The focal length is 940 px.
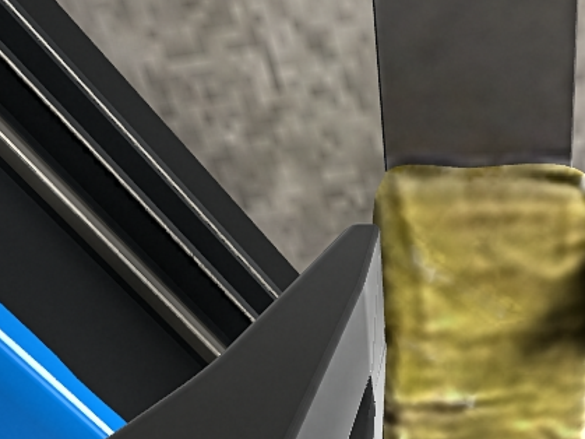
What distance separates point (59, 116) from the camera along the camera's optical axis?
16.2cm

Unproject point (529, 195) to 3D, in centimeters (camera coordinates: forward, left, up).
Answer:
(8.3, -2.1, 0.2)

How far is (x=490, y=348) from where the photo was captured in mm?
92

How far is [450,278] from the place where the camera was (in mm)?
89

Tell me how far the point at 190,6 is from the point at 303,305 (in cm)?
12.9

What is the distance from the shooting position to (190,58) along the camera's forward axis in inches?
7.61

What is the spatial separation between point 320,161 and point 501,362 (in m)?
0.113

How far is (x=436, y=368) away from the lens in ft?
0.314

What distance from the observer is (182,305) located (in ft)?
0.557

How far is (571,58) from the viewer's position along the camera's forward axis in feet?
0.253

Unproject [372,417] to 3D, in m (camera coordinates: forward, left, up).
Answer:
(0.083, -0.007, -0.017)

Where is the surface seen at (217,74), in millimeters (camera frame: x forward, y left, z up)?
(194, 15, 30)

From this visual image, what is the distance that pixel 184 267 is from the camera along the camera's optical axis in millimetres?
176

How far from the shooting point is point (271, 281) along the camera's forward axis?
0.579ft
